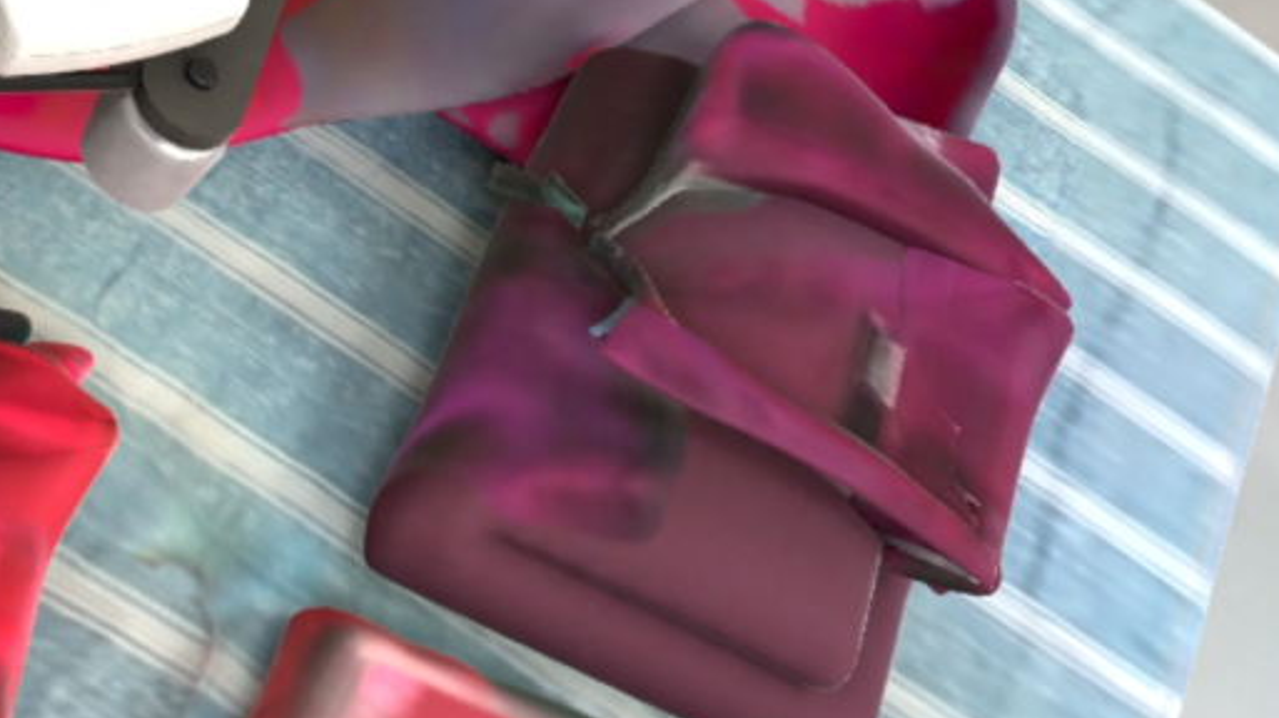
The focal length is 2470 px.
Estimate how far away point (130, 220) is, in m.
0.899
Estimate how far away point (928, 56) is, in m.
1.133
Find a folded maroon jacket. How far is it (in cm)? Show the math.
Location: (701, 474)
Edges: (484, 253), (1012, 510)
Size in the image = sqrt((1012 - 484)^2 + (510 - 253)^2) = 587 px
True size ≈ 21.5 cm
Distance from the camera = focal length * true size / size in the image = 2470 * 21.5 / 587 = 90.5 cm
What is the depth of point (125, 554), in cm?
82.2
